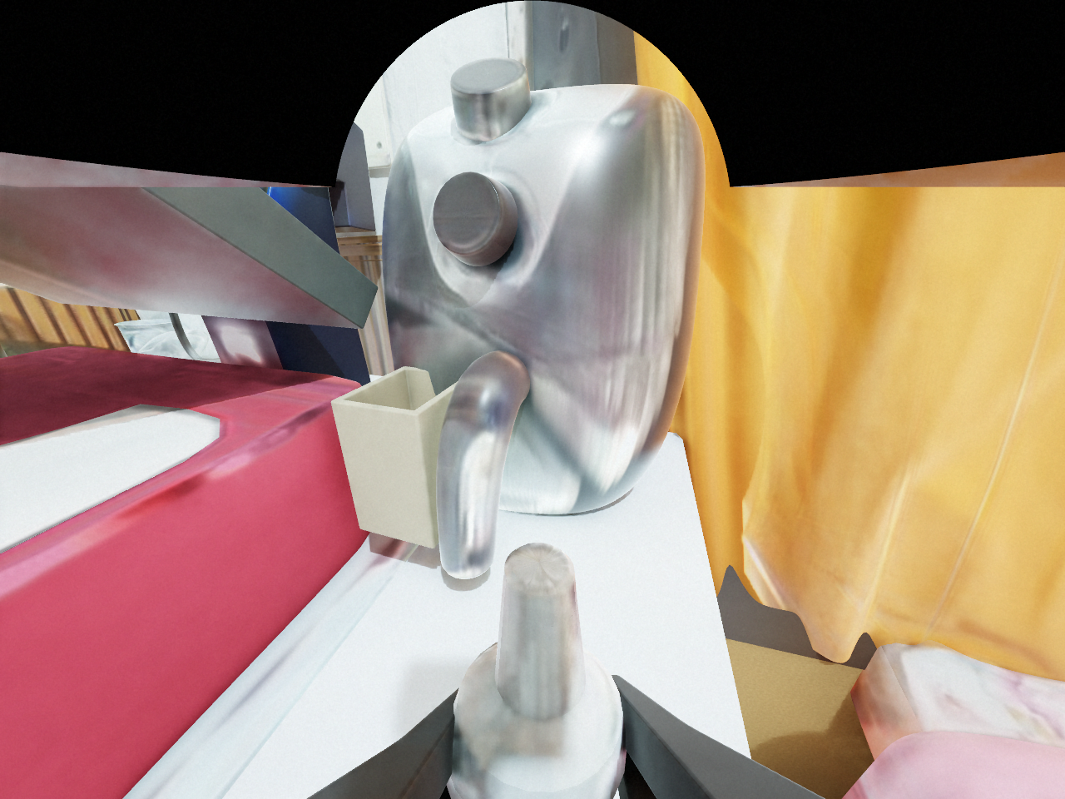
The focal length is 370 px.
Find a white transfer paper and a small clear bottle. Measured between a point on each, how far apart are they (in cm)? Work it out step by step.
White transfer paper: at (137, 449), depth ≈ 20.6 cm
Small clear bottle: at (566, 726), depth ≈ 6.7 cm
Offset across the image ≈ 23.1 cm
Depth offset = 20.6 − 6.7 = 13.9 cm
Total distance = √(offset across the image² + depth offset²) = √(23.1² + 13.9²) = 27.0 cm
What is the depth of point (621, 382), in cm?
22.9
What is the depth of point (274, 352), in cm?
38.0
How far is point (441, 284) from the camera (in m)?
0.228
